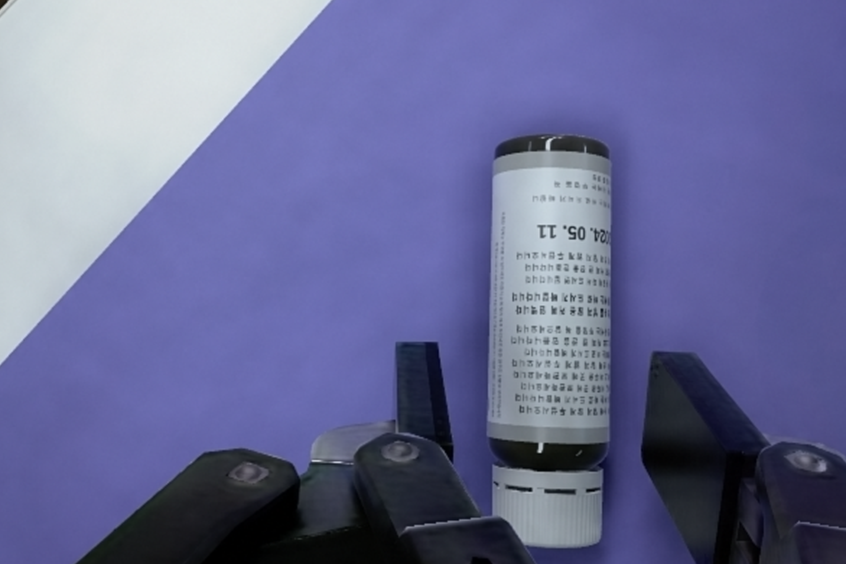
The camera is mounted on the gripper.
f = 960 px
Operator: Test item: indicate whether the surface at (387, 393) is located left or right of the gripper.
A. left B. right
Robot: A. left
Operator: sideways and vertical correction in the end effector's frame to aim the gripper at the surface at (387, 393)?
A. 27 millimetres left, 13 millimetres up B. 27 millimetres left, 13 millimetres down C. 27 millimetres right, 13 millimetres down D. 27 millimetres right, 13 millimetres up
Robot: B. 27 millimetres left, 13 millimetres down
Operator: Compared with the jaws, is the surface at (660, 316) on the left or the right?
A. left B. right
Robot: B. right
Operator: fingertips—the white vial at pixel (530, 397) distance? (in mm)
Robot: 10 millimetres
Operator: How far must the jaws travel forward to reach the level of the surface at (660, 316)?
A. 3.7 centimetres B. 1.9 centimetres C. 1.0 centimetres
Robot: A. 3.7 centimetres
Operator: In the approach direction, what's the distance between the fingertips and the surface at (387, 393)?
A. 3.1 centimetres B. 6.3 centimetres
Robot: A. 3.1 centimetres
